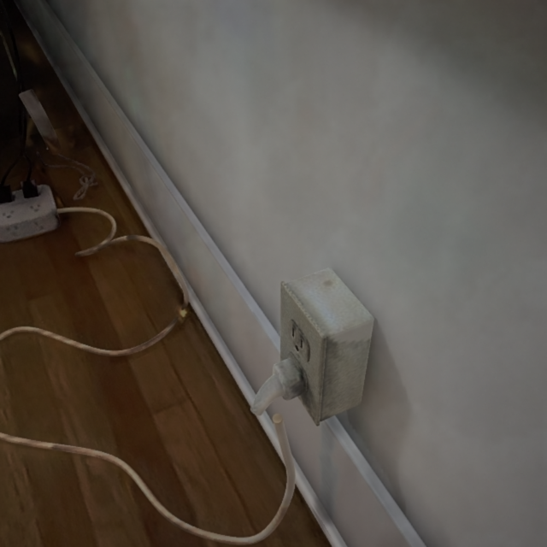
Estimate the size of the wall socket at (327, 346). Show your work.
Real size ≈ 12.1 cm
Endpoints: (327, 268), (327, 418)
Apparent size = 418 − 268 = 150 px
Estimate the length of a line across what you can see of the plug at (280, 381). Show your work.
Real size ≈ 4.0 cm
Endpoints: (255, 395), (300, 372)
Apparent size = √((300 − 255)² + (395 − 372)²) = 51 px
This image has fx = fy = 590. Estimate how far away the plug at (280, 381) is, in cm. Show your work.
Distance from the camera = focal length × real size ÷ apparent size = 590 × 4.0 ÷ 51 = 46.3 cm
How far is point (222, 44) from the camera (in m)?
0.524
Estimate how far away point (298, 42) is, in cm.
40.2
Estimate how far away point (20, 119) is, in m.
1.106
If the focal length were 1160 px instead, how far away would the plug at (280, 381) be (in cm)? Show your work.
Distance from the camera = focal length × real size ÷ apparent size = 1160 × 4.0 ÷ 51 = 91.0 cm
